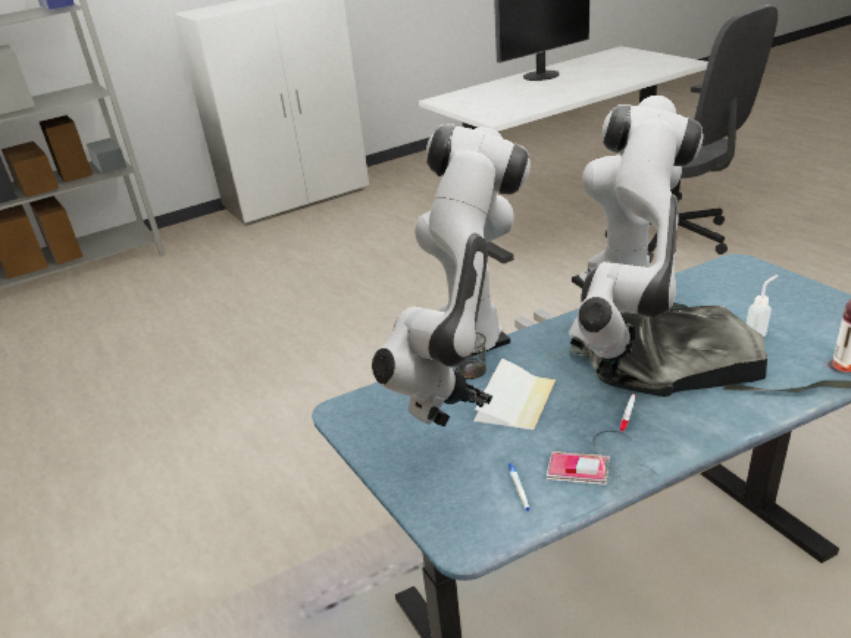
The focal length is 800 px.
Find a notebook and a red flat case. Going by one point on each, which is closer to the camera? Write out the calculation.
Notebook: at (522, 399), depth ~ 194.6 cm
Red flat case: at (556, 457), depth ~ 175.1 cm
Compare the depths: 175.1 < 194.6
Closer to the camera: red flat case
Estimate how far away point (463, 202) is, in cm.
154.6
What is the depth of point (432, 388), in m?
1.628
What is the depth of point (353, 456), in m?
1.855
